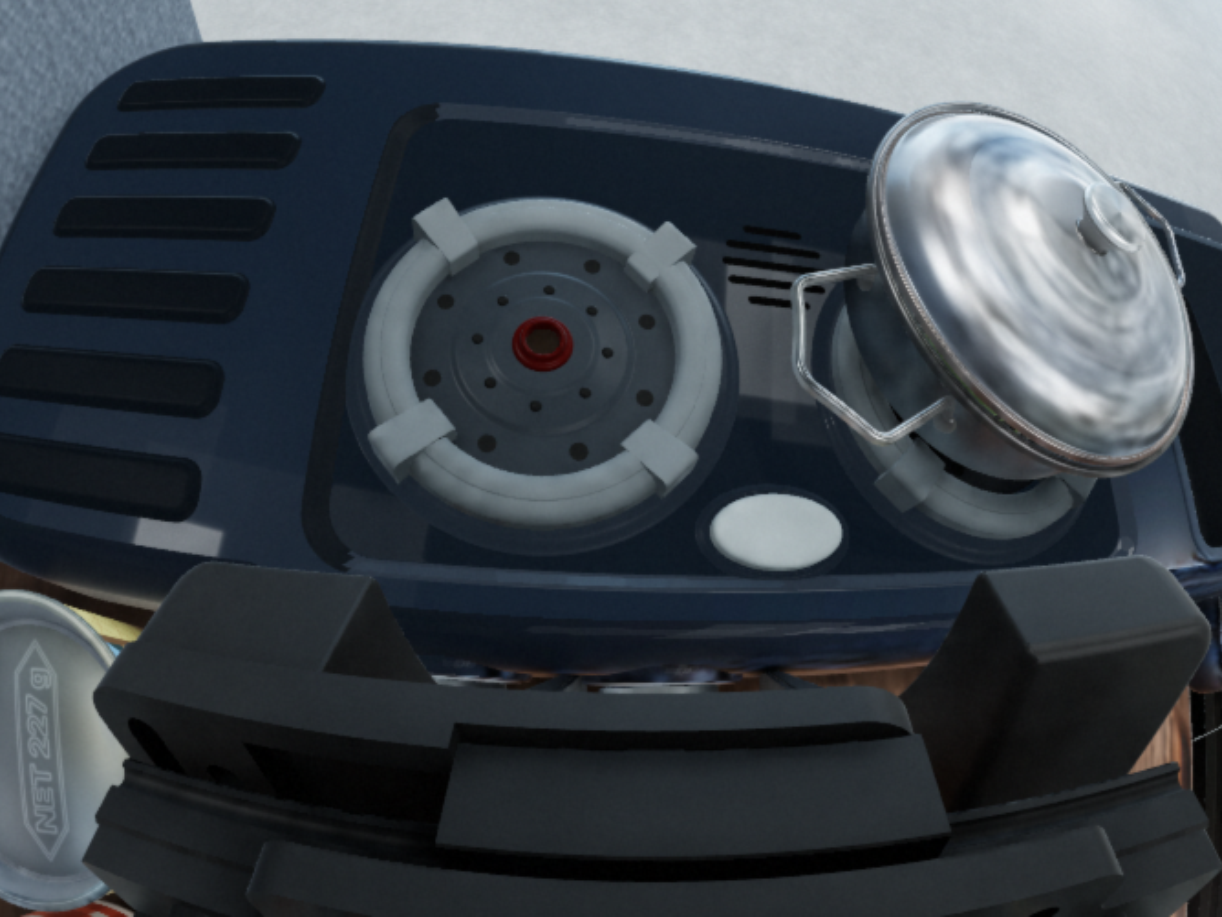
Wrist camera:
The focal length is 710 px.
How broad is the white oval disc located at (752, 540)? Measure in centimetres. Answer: 1.6 cm
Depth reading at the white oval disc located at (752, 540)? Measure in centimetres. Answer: 14.5 cm
